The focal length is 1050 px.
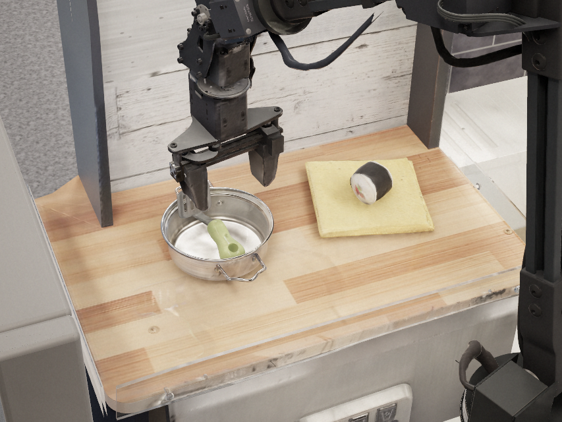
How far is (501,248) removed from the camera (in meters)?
0.938

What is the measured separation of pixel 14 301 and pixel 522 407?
294 mm

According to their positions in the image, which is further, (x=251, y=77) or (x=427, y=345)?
(x=427, y=345)

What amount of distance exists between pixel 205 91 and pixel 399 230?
25.0cm

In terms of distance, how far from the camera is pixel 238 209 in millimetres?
952

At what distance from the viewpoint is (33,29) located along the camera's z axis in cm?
241.0

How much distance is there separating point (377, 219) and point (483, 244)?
0.319 ft

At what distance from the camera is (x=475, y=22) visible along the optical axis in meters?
0.510

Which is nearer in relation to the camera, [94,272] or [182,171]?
[182,171]

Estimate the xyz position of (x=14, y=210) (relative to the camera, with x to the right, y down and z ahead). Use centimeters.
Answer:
(-15.1, 0.0, 60.1)

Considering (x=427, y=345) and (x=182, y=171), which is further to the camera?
(x=427, y=345)

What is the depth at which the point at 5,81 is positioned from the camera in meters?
2.240

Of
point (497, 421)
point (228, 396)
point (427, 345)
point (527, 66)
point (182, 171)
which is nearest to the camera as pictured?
point (527, 66)

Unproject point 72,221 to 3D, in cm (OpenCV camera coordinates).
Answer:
(-18.9, 0.9, 95.9)

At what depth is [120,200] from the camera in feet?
3.224

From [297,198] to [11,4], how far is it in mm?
1711

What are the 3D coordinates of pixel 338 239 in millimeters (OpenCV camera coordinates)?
(51, 26, 944)

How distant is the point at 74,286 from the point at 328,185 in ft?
0.837

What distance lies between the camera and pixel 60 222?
3.140ft

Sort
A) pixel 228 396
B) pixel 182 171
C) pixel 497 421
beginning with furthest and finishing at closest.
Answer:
pixel 228 396, pixel 182 171, pixel 497 421

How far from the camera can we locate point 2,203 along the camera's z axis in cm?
60.6

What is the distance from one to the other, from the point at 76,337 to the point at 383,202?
490mm

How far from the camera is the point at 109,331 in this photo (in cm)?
85.3
